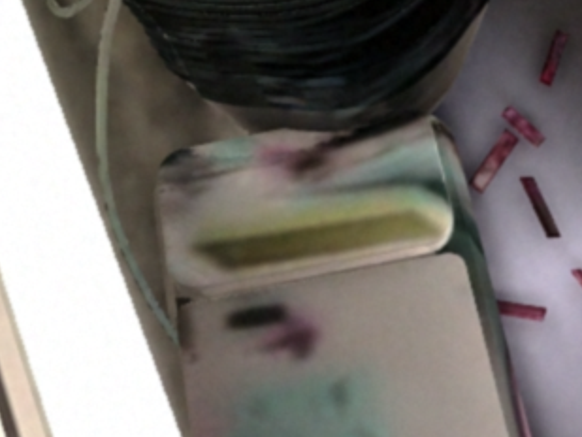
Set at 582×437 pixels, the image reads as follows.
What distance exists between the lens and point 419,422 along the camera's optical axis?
0.403 metres

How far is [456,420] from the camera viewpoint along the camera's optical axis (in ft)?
1.318

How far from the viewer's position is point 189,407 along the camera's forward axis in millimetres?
416

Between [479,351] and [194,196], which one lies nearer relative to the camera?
[479,351]

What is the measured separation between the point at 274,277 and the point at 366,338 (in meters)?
0.042

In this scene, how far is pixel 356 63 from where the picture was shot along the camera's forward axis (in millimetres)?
424

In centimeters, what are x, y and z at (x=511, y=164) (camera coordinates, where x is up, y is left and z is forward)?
(2.2, -9.0, 46.1)

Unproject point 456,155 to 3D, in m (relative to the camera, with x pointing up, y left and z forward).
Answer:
(0.025, -0.066, 0.449)

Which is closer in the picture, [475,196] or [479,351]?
[479,351]

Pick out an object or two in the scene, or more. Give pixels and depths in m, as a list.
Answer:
- rounded rectangular box (388, 285): 0.422 m

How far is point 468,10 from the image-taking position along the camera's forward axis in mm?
424

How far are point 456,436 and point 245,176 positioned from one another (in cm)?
12.8

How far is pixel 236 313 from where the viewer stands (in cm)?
42.5

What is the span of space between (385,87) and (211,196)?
0.080 meters

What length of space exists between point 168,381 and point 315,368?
68 millimetres

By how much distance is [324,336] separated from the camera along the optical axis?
0.418 m

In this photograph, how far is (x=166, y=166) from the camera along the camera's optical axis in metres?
0.449
